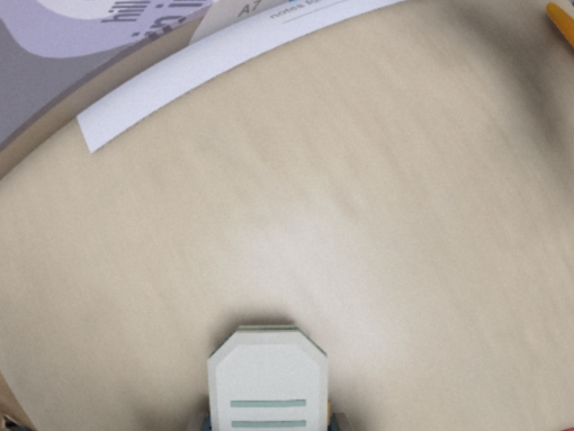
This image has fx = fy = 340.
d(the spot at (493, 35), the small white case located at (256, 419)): 0.259 m
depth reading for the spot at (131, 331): 0.139 m
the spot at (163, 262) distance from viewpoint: 0.145 m
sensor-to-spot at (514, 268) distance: 0.151 m
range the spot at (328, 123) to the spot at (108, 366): 0.160 m
